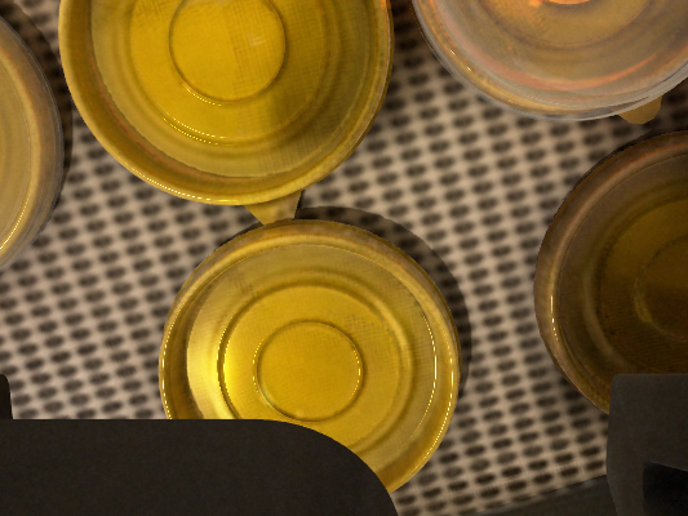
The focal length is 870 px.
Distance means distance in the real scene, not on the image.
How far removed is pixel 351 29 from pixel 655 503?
0.117 meters

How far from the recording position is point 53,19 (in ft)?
0.609

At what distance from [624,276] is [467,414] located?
0.049 metres

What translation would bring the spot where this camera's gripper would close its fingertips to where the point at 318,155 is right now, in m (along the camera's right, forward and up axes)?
(-0.001, 0.071, 0.044)

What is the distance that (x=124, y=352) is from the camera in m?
0.203

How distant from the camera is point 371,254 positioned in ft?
0.604

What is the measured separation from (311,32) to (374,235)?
0.045 metres

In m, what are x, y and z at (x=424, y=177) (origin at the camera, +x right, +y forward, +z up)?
(0.018, 0.191, 0.018)

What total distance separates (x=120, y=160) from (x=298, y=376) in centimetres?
6.1

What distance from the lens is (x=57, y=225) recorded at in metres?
0.196

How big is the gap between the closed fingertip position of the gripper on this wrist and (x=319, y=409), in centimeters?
8.5

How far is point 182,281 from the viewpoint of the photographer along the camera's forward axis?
0.199 m

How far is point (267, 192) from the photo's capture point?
182mm

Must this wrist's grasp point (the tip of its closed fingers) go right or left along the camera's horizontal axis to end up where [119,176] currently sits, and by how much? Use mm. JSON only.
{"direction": "left", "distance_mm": 45}

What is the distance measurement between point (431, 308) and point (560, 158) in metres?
0.044

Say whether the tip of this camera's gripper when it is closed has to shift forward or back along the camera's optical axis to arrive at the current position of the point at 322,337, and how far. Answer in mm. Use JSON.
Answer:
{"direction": "forward", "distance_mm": 80}

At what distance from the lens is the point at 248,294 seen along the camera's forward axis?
195 mm

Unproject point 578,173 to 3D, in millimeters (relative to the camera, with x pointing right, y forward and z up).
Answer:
(52, 190, 19)

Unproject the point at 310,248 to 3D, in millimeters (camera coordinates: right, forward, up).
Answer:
(-7, 192, 2)

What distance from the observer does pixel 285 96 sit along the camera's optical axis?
183 millimetres

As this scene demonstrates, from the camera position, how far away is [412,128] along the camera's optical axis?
189 millimetres

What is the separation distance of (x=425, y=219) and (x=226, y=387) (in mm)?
59
